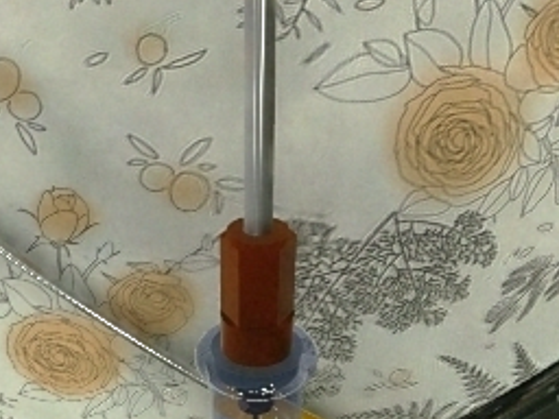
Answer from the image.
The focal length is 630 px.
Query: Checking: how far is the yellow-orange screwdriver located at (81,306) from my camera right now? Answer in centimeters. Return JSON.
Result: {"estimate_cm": 18.3}
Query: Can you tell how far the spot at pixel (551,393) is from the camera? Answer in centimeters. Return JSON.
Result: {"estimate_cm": 23.5}
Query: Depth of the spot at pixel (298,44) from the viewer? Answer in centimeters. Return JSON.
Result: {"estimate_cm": 15.8}
